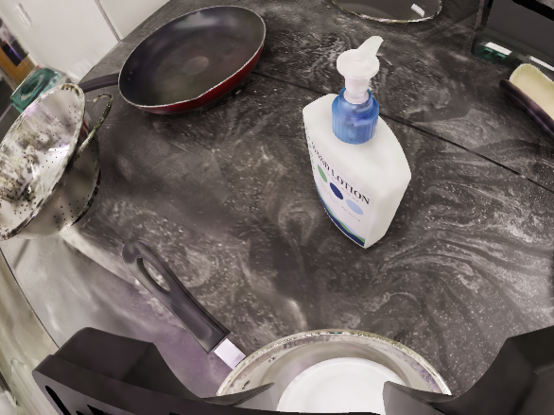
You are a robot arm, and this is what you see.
1. Along the direction of approach, how far does pixel [184, 195] lie ahead of the tips? Roughly is fine.
Pixel [184, 195]: 24 cm.
2. The glasses case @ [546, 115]: how far in front of the fingers, along the direction the hand points? Roughly is fine.
24 cm more.
3. Where is the white pump bottle @ [363, 212] relative to my fingertips, in my own frame? Roughly is fine.
You'd move 2 cm right, 6 cm up and 12 cm forward.
